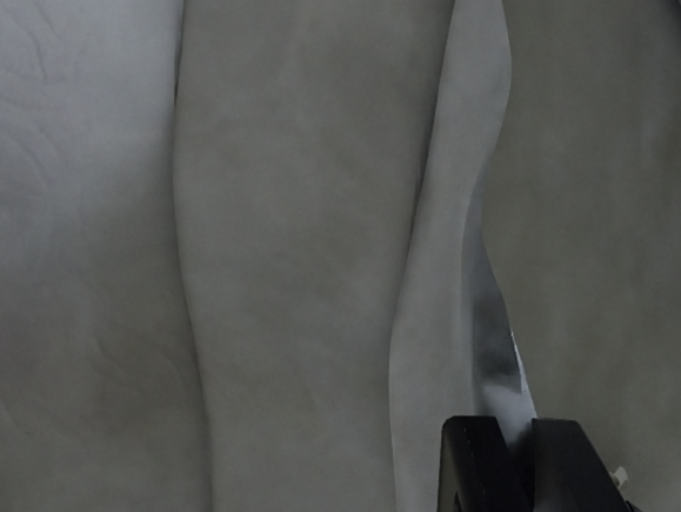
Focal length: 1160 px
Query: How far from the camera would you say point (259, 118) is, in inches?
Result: About 9.4 inches.
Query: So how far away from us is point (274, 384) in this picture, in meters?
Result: About 0.258 meters.
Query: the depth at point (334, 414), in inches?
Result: About 9.8 inches.
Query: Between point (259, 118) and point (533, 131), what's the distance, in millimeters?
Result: About 73 millimeters.
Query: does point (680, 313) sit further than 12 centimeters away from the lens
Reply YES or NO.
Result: YES.
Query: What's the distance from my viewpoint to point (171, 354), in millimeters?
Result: About 271 millimeters.
